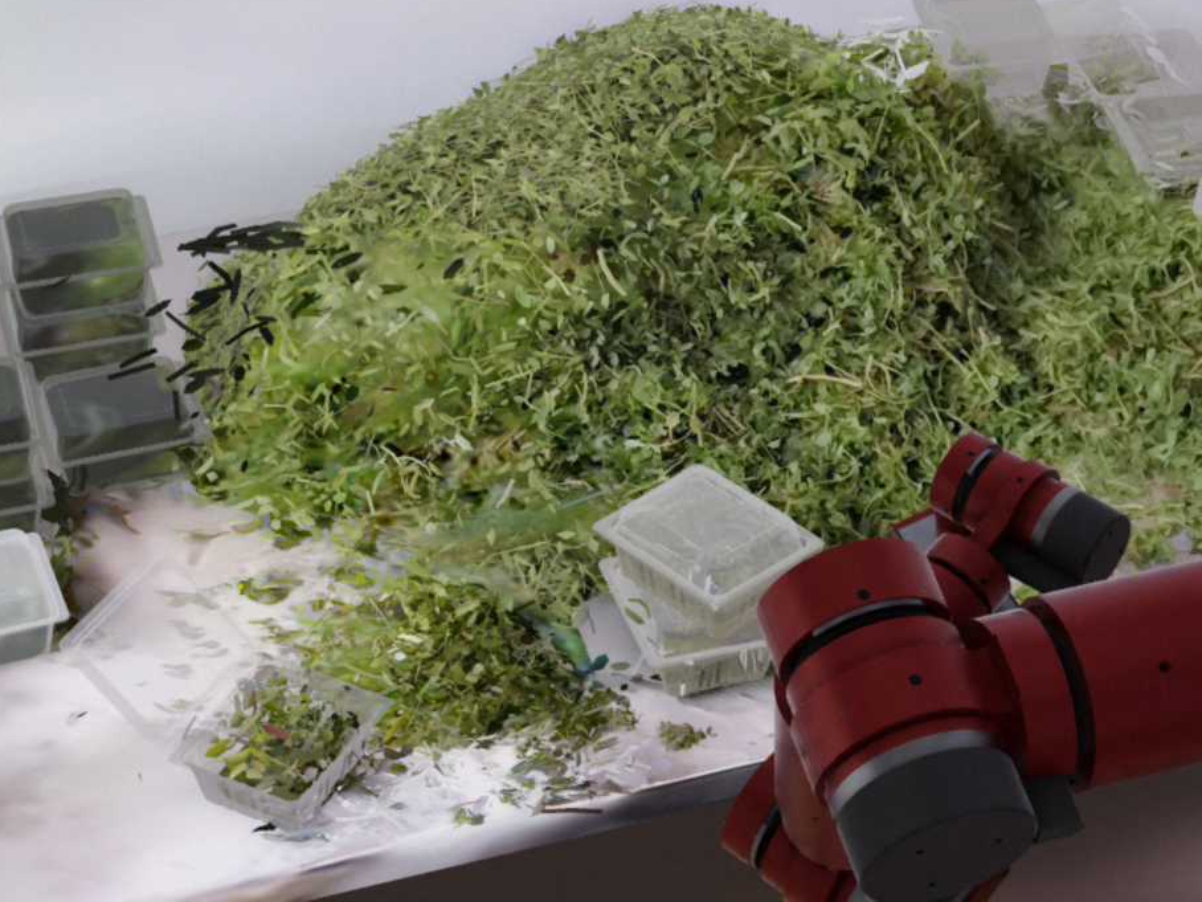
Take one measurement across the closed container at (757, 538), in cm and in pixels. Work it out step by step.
Physical size: about 10.0 cm
Opposite edges: (663, 602), (741, 488)
Apparent size = sqrt((741 - 663)^2 + (602 - 488)^2) = 138 px
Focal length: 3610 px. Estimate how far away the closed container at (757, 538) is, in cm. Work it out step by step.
Depth = focal length * physical size / apparent size = 3610 * 10.0 / 138 = 261.6 cm
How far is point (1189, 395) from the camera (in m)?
2.82
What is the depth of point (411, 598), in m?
2.64
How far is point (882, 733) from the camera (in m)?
1.85
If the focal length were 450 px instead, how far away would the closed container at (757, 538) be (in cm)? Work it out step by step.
Depth = focal length * physical size / apparent size = 450 * 10.0 / 138 = 32.6 cm
